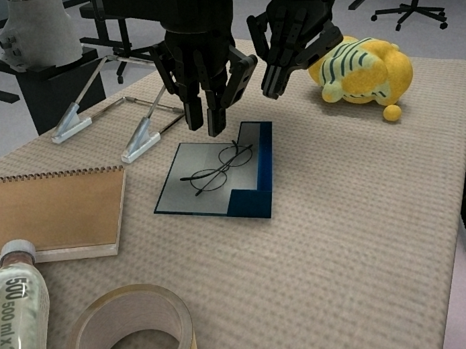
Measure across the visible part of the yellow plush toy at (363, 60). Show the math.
Real span ≈ 10.3 cm
Edge pixels: (351, 102), (371, 38)
Apparent span = √((371 - 351)² + (102 - 38)²) = 67 px
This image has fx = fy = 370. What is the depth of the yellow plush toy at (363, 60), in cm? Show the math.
Depth = focal length · real span / apparent span = 370 · 10.3 / 67 = 56.9 cm
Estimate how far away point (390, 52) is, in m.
0.58
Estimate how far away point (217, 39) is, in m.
0.37
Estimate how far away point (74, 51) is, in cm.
87.1
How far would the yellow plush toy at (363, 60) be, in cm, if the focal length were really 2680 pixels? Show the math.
Depth = focal length · real span / apparent span = 2680 · 10.3 / 67 = 412.0 cm
